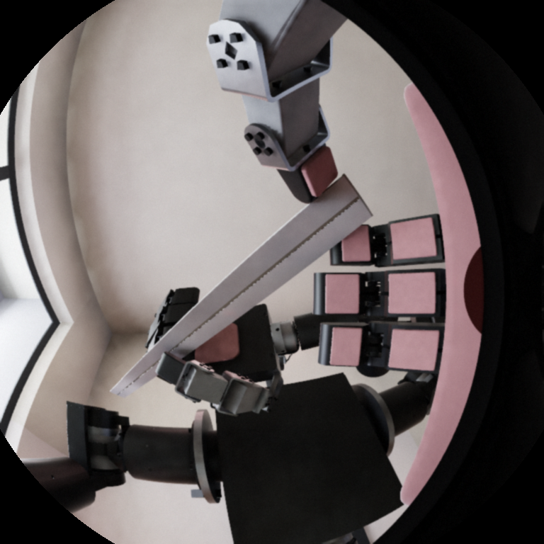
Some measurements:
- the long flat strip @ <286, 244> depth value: 0.130 m
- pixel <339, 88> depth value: 1.062 m
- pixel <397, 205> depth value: 1.599 m
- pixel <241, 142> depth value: 1.163 m
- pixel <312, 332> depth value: 0.270 m
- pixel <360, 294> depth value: 0.130 m
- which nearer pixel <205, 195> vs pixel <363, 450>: pixel <363, 450>
